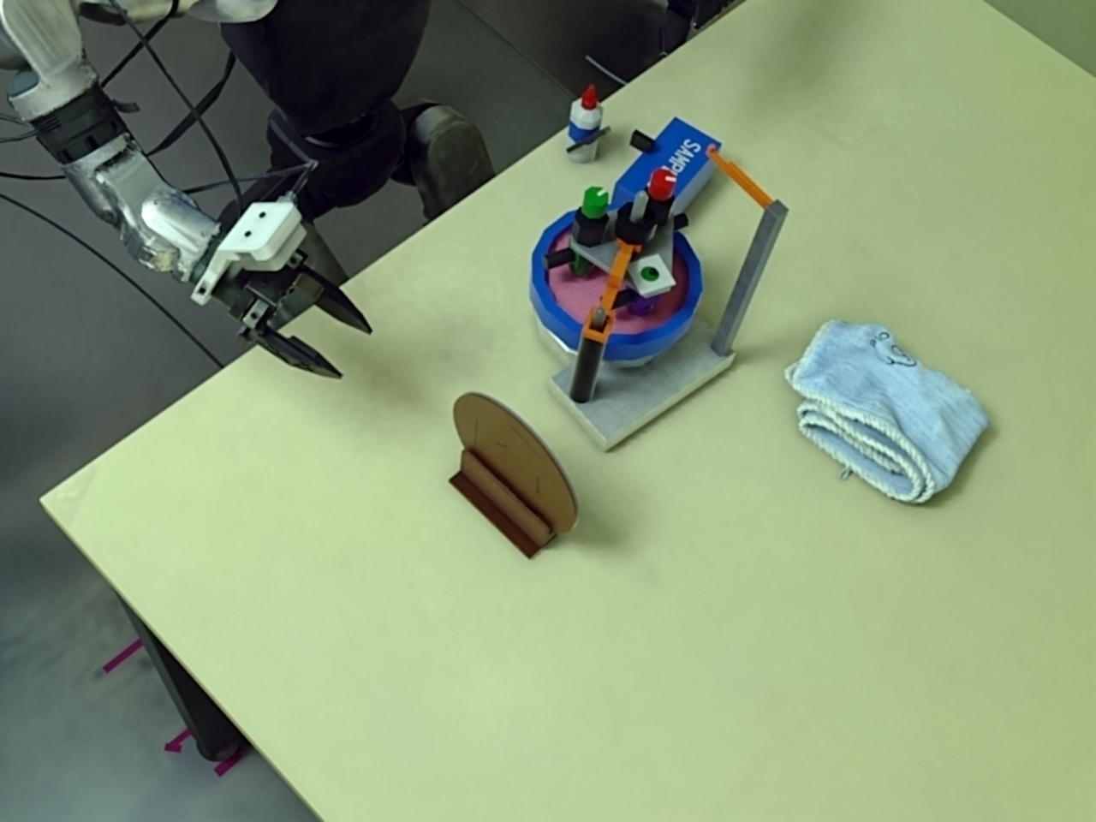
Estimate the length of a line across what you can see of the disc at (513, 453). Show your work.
Physical span ≈ 14.4 cm
Edges: (457, 398), (578, 517)
Span in the image = sqrt((578 - 457)^2 + (517 - 398)^2) = 170 px
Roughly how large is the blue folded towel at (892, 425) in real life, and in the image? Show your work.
Physical span ≈ 17.5 cm
Edges: (801, 358), (955, 472)
Span in the image = sqrt((955 - 801)^2 + (472 - 358)^2) = 192 px
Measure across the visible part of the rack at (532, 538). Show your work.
Physical span ≈ 10.6 cm
Edges: (459, 469), (544, 547)
Span in the image = sqrt((544 - 459)^2 + (547 - 469)^2) = 115 px
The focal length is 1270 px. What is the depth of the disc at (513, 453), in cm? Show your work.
Depth = focal length * physical span / span in the image = 1270 * 14.4 / 170 = 107.6 cm
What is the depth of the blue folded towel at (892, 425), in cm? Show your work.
Depth = focal length * physical span / span in the image = 1270 * 17.5 / 192 = 115.8 cm
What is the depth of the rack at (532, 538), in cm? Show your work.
Depth = focal length * physical span / span in the image = 1270 * 10.6 / 115 = 117.1 cm
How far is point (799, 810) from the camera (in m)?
1.026
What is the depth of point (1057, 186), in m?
1.393
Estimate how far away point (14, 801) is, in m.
1.696
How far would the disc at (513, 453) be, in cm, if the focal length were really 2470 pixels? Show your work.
Depth = focal length * physical span / span in the image = 2470 * 14.4 / 170 = 209.2 cm
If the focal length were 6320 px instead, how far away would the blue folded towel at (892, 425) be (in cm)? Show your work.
Depth = focal length * physical span / span in the image = 6320 * 17.5 / 192 = 576.0 cm
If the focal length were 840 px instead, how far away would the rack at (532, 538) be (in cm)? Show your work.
Depth = focal length * physical span / span in the image = 840 * 10.6 / 115 = 77.4 cm
